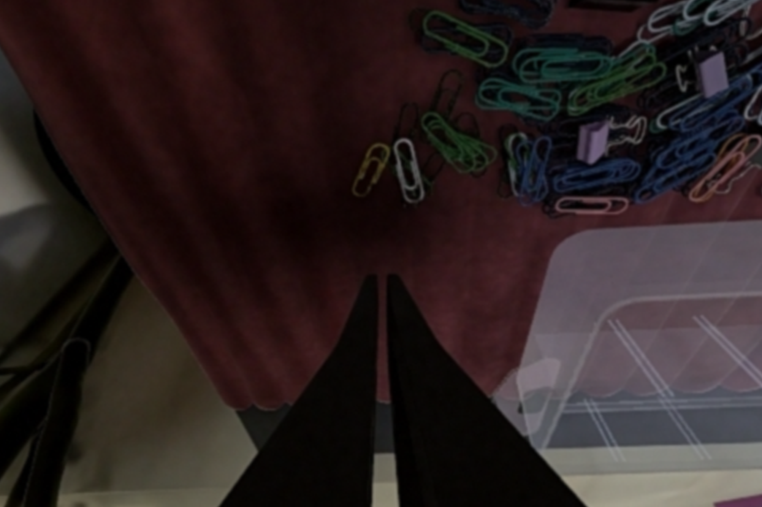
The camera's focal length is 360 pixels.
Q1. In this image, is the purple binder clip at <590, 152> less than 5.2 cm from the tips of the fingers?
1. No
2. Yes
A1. 1.

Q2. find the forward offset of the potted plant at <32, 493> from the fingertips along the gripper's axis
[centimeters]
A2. 1.0 cm

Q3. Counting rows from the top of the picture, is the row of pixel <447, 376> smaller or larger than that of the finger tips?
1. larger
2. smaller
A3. 1.

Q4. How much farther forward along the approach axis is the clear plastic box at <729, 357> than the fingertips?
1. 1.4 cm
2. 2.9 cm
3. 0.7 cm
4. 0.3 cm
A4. 2.

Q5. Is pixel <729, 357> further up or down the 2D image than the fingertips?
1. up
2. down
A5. 2.

